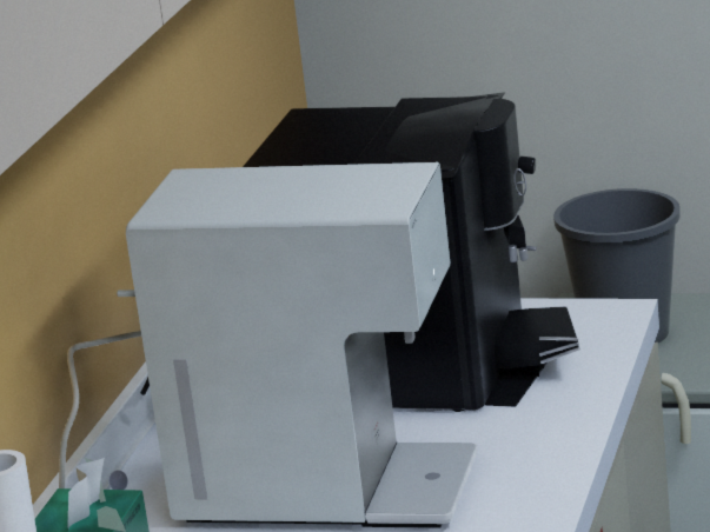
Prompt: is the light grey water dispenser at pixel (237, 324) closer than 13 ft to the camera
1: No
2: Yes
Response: 2

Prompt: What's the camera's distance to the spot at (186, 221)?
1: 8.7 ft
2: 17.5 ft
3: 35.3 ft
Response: 1

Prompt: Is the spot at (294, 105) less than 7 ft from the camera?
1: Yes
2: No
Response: 2

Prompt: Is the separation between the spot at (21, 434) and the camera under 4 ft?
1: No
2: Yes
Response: 1

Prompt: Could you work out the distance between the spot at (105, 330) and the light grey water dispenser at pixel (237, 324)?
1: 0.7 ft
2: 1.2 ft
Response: 2

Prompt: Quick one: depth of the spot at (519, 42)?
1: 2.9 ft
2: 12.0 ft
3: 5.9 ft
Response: 2

